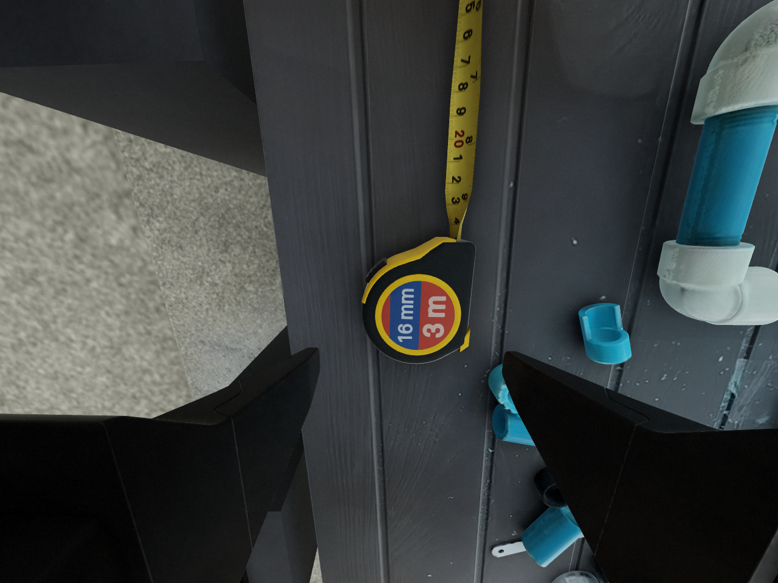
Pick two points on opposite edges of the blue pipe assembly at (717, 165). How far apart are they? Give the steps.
Actual span ~ 12.4 cm
Edges: (717, 49), (717, 324)
Apparent span = 324 - 49 = 275 px
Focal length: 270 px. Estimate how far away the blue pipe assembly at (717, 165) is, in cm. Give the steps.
Depth = focal length * actual span / apparent span = 270 * 12.4 / 275 = 12.2 cm
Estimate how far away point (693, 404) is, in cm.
18.4
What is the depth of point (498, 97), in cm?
13.8
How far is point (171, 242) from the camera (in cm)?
87.7
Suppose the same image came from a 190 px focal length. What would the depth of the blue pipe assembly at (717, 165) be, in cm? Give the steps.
Depth = focal length * actual span / apparent span = 190 * 12.4 / 275 = 8.6 cm
